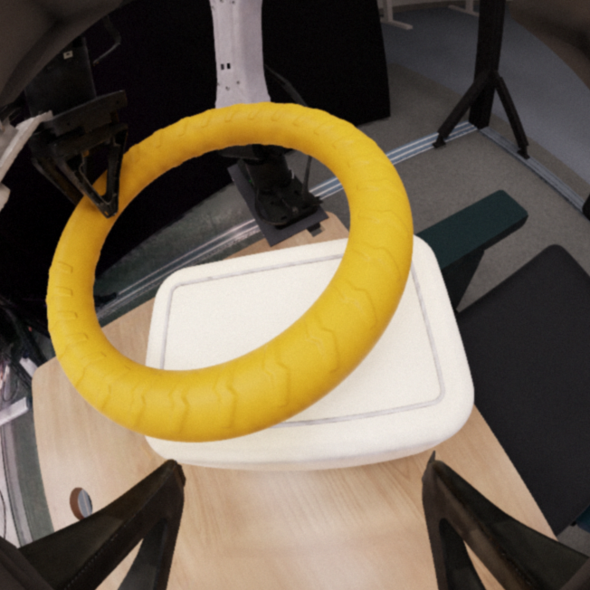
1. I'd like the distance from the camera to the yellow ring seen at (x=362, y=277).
About 15.6 cm
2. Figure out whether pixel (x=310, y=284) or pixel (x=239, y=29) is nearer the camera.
Pixel (x=310, y=284)
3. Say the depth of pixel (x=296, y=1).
About 91.1 cm
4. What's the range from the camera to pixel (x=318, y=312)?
About 15.4 cm
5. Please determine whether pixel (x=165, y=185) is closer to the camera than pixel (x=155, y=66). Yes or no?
No
